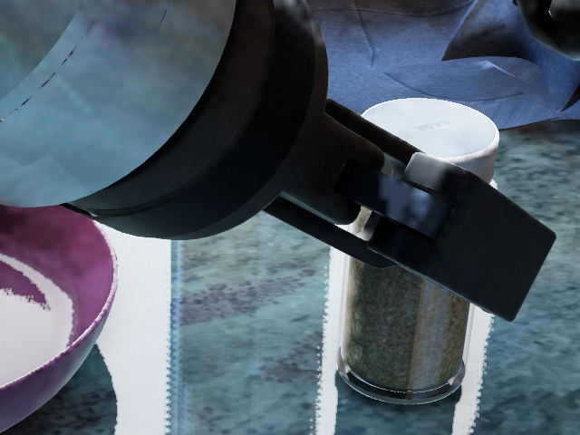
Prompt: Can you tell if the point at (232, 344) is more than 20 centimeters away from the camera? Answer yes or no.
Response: yes

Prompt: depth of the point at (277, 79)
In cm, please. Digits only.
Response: 31.9

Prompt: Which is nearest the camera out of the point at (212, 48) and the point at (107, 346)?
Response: point at (212, 48)

